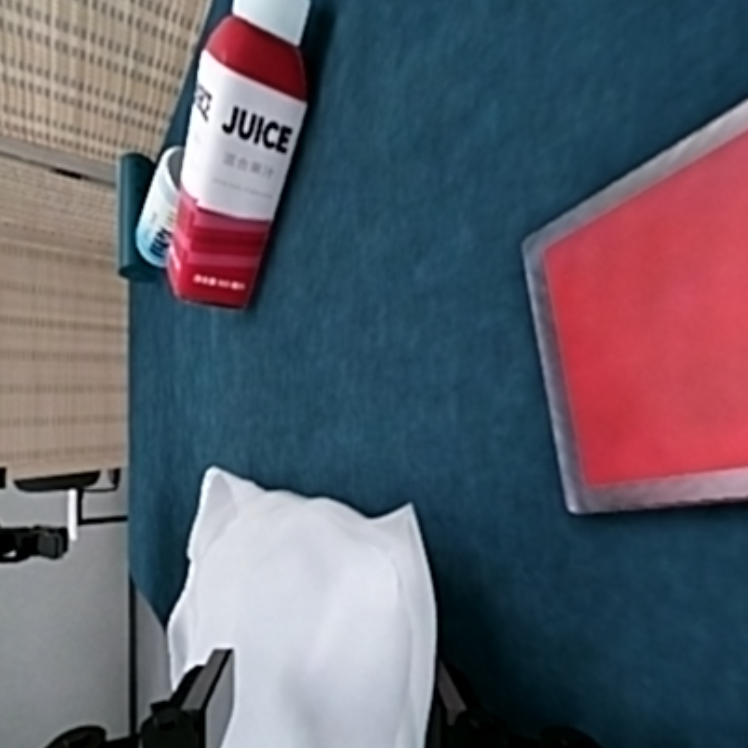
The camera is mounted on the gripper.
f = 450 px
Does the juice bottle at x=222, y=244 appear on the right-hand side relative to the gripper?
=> no
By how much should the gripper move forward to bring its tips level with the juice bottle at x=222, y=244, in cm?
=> ~15.9 cm
